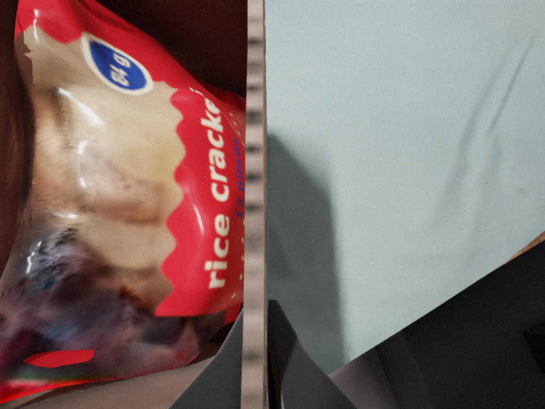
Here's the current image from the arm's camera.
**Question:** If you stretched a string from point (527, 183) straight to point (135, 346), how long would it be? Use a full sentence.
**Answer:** The straight-line distance between point (527, 183) and point (135, 346) is 399 mm.

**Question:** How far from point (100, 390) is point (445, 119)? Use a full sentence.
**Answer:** The Euclidean distance from point (445, 119) to point (100, 390) measures 383 mm.

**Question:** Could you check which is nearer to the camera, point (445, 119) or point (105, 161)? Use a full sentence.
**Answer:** The nearer to the camera, of point (445, 119) and point (105, 161), is point (105, 161).

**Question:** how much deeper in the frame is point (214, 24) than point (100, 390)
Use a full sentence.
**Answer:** From the viewpoint, point (214, 24) is farther than point (100, 390) by approximately 84 mm.

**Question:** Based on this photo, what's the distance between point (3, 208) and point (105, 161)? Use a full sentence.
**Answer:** As the crow flies, point (3, 208) to point (105, 161) is 51 mm.

